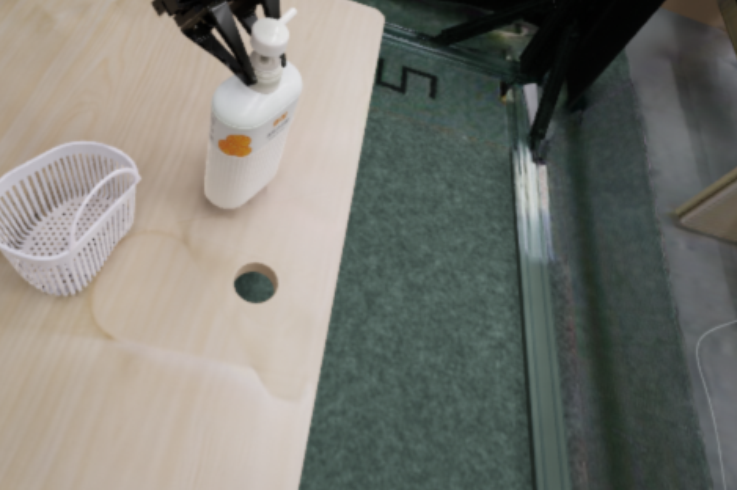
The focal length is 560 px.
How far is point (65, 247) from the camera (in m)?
0.591
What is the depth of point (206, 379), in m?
0.562
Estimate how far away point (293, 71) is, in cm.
54.9
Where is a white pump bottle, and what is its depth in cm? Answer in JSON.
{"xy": [244, 145], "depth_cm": 54.1}
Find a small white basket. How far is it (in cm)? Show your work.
Location: (87, 237)
Edges: (11, 263), (123, 152)
Apparent size = sqrt((123 - 11)**2 + (263 - 152)**2) = 158 px
Real size ~ 14.2 cm
Distance = focal length * real size / apparent size = 560 * 14.2 / 158 = 50.3 cm
